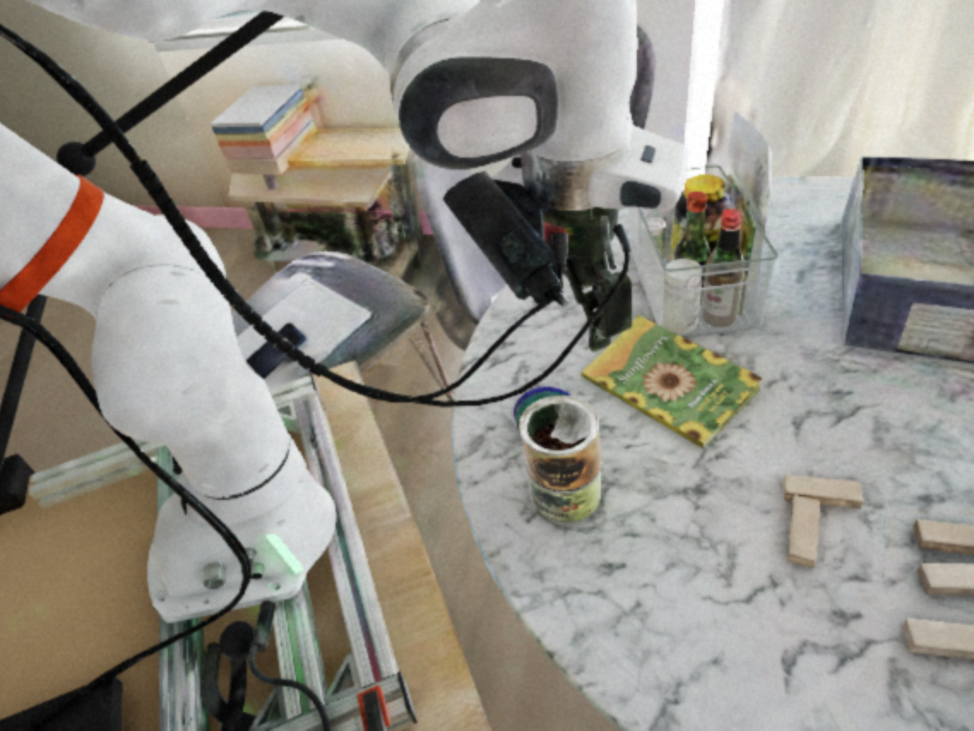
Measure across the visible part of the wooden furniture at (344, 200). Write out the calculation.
Real span ≈ 62.8 cm
Edge pixels: (241, 200), (415, 200)
Span in the image = 415 − 241 = 174 px
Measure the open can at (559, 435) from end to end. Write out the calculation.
Real span ≈ 10.3 cm
Edge pixels: (557, 395), (562, 489)
Span in the image = √((562 − 557)² + (489 − 395)²) = 94 px
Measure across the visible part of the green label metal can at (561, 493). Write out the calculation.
Real span ≈ 8.1 cm
Edge pixels: (529, 491), (600, 496)
Span in the image = √((600 − 529)² + (496 − 491)²) = 71 px
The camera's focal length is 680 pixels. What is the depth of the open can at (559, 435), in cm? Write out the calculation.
Depth = focal length × real span ÷ span in the image = 680 × 10.3 ÷ 94 = 74.5 cm
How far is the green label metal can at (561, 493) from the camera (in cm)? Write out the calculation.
Depth = focal length × real span ÷ span in the image = 680 × 8.1 ÷ 71 = 77.6 cm
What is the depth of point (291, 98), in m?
2.311
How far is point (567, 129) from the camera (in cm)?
48.7
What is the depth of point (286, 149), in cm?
228.8
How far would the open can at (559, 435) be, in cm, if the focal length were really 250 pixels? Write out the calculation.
Depth = focal length × real span ÷ span in the image = 250 × 10.3 ÷ 94 = 27.4 cm
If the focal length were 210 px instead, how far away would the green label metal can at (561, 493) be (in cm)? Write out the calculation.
Depth = focal length × real span ÷ span in the image = 210 × 8.1 ÷ 71 = 24.0 cm
